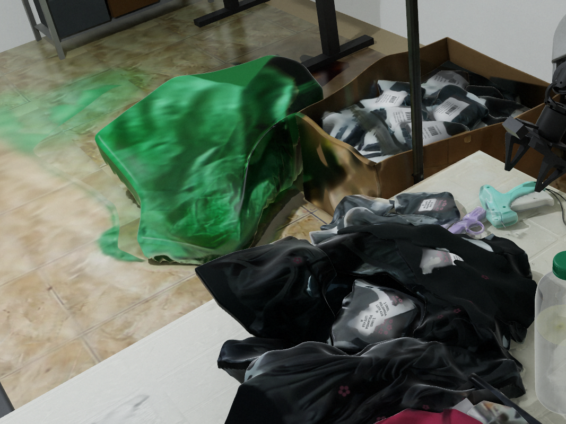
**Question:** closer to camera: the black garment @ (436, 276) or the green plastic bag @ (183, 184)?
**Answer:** The black garment.

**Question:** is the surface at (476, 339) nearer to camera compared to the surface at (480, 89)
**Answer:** Yep.

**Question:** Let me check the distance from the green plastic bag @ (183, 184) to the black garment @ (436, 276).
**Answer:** 1.79 m.

